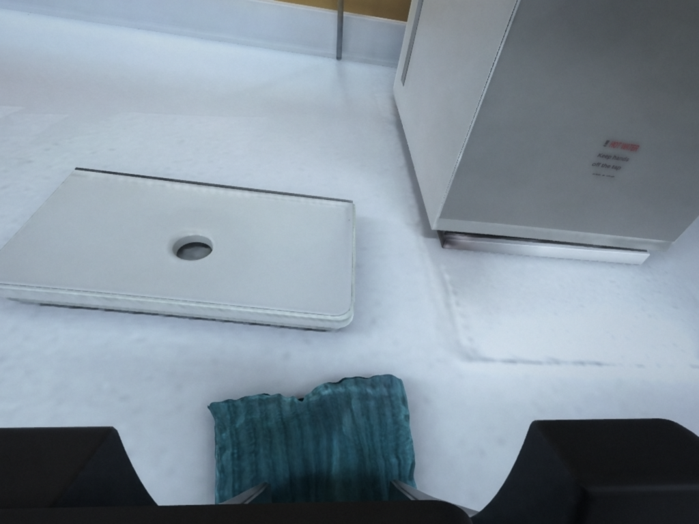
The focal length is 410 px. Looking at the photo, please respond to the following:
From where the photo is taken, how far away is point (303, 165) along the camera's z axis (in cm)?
34.5

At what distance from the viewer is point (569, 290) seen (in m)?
0.283

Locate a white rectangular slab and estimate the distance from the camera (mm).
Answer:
(218, 265), 218 mm

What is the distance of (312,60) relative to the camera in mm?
522

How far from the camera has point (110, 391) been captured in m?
0.188

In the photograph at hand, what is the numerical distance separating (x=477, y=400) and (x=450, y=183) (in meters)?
0.127

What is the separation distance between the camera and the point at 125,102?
14.85 inches

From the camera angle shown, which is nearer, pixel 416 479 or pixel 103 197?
pixel 416 479

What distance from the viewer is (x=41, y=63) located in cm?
40.7

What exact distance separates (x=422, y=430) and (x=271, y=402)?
0.074m

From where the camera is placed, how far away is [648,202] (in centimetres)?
27.0

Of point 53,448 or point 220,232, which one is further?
point 220,232

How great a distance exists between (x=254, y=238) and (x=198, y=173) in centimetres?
11.4

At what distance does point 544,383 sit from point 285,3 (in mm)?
514

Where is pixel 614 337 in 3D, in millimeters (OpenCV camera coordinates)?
(166, 47, 258)

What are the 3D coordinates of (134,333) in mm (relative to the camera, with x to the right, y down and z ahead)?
(-110, 37, 210)

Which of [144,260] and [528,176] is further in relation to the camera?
[528,176]

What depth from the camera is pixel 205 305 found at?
0.199m
